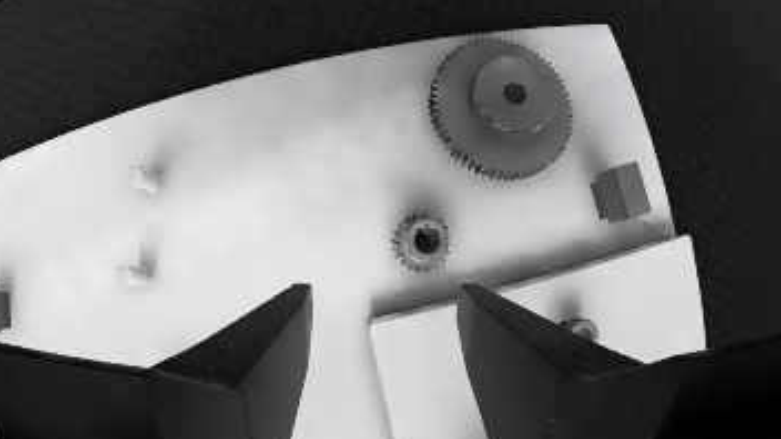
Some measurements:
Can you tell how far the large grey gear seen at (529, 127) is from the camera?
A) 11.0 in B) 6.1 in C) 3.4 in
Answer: B
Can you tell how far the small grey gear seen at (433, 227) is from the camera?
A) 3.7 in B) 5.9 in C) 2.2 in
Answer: B
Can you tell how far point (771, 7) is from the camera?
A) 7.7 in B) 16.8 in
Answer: A
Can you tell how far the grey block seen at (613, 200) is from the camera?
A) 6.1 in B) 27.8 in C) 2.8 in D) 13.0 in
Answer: A
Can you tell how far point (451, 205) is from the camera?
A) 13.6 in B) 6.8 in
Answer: B
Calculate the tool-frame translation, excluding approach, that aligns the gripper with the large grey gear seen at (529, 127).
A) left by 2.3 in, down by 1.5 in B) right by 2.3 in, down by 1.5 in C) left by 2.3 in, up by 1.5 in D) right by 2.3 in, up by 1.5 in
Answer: D
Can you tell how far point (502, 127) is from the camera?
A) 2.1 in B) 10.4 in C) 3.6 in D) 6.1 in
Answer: D
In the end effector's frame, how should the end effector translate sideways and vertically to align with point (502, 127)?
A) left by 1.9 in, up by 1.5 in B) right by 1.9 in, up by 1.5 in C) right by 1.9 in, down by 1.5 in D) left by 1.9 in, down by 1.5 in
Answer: B
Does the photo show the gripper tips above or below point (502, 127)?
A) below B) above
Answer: A
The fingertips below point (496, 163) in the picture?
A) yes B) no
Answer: A
